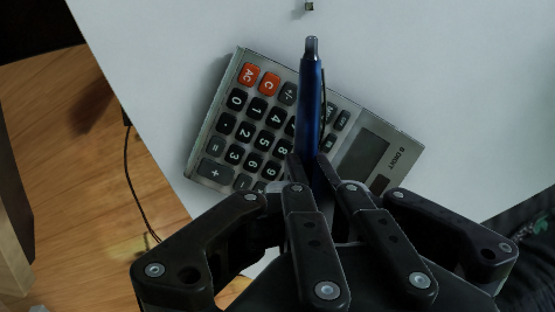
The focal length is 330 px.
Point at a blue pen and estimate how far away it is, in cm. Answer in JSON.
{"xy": [311, 67], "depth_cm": 14.0}
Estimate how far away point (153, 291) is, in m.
0.081
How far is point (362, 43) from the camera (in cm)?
19.9
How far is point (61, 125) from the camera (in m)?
0.982
